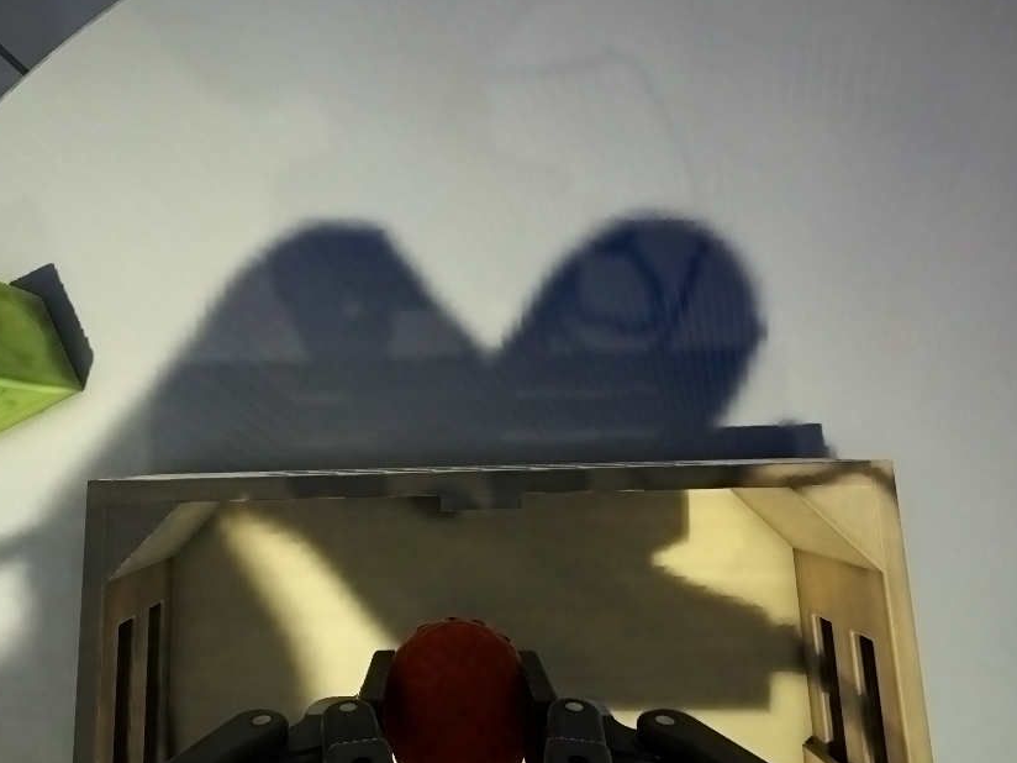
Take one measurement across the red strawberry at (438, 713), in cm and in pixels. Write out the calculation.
True span ≈ 3.6 cm
Edge pixels: (390, 713), (523, 713)
Apparent span = 523 − 390 = 133 px
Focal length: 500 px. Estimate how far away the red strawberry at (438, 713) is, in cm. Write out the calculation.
Distance from the camera = focal length × true span ÷ apparent span = 500 × 3.6 ÷ 133 = 13.5 cm
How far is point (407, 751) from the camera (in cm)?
12.9
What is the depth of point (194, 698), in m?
0.224
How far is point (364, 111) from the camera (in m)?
0.262
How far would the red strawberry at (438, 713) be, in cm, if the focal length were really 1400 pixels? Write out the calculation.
Distance from the camera = focal length × true span ÷ apparent span = 1400 × 3.6 ÷ 133 = 37.9 cm
